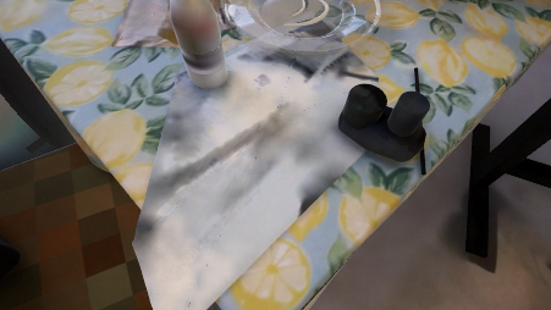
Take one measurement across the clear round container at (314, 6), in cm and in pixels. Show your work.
True span ~ 23.5 cm
Endpoints: (221, 6), (380, 6)
Span in the image = 380 - 221 = 159 px
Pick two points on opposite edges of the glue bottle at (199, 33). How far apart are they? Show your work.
True span ~ 4.6 cm
Endpoints: (177, 39), (219, 28)
Span in the image = sqrt((219 - 177)**2 + (39 - 28)**2) = 43 px
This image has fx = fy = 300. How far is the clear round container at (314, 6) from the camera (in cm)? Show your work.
Depth = focal length * true span / span in the image = 300 * 23.5 / 159 = 44.3 cm
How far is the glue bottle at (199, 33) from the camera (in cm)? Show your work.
Depth = focal length * true span / span in the image = 300 * 4.6 / 43 = 32.1 cm
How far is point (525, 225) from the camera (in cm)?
114.9
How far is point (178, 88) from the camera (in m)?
0.370
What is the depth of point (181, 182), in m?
0.308
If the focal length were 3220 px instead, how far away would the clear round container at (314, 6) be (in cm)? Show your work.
Depth = focal length * true span / span in the image = 3220 * 23.5 / 159 = 475.9 cm
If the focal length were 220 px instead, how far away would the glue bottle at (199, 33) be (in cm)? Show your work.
Depth = focal length * true span / span in the image = 220 * 4.6 / 43 = 23.5 cm
